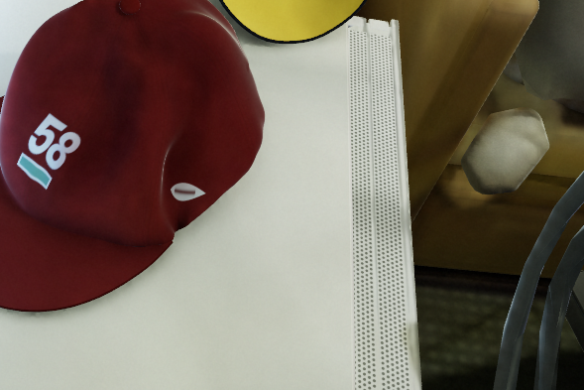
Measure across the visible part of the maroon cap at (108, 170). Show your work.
True span ~ 16.6 cm
Opposite edges: (13, 70), (173, 237)
Span in pixels = sqrt((173 - 13)**2 + (237 - 70)**2) = 231 px
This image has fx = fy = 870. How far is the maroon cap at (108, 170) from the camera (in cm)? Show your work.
Distance = focal length * true span / span in pixels = 870 * 16.6 / 231 = 62.5 cm
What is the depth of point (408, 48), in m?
1.359
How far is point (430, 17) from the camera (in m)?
1.272
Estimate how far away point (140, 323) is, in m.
0.600
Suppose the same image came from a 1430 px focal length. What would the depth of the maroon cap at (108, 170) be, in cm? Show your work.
Distance = focal length * true span / span in pixels = 1430 * 16.6 / 231 = 102.8 cm
